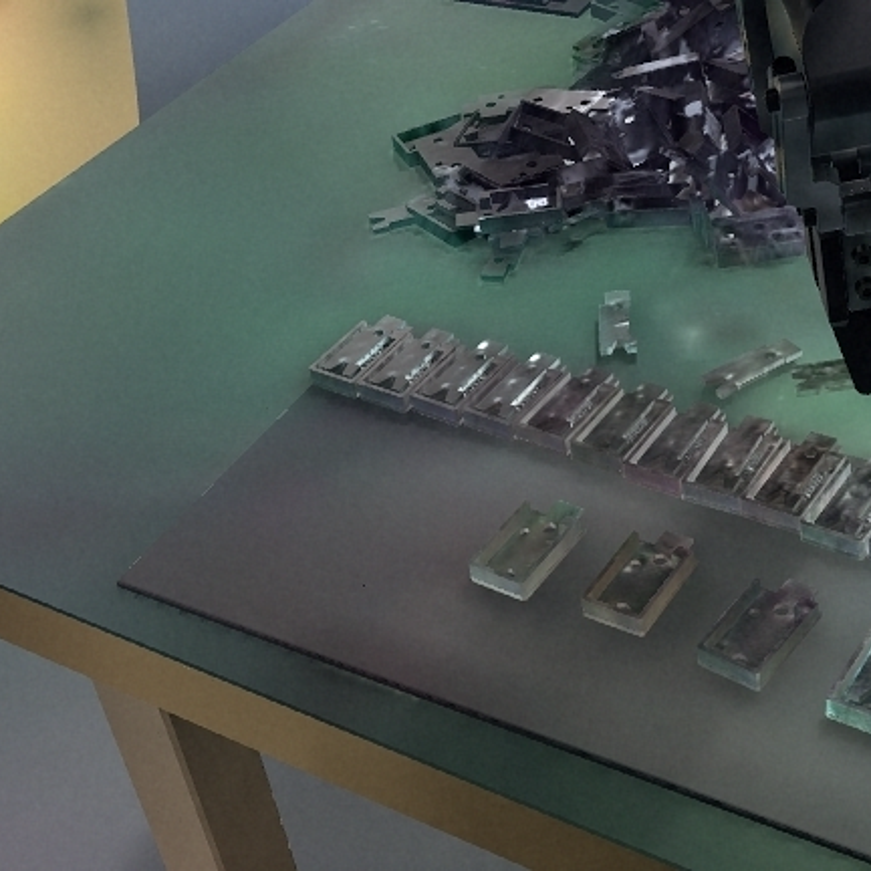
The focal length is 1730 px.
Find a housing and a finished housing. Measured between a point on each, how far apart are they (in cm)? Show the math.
Housing: at (726, 642), depth ≈ 44.5 cm
Finished housing: at (855, 492), depth ≈ 47.5 cm
Gap across the image ≈ 5.5 cm
Depth gap = 47.5 − 44.5 = 3.0 cm
Straight-line distance = √(gap across the image² + depth gap²) = √(5.5² + 3.0²) = 6.3 cm
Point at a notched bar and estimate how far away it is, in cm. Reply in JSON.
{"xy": [821, 374], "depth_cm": 47.9}
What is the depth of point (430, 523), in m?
0.501
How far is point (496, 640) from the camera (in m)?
0.461
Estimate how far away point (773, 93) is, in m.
0.382
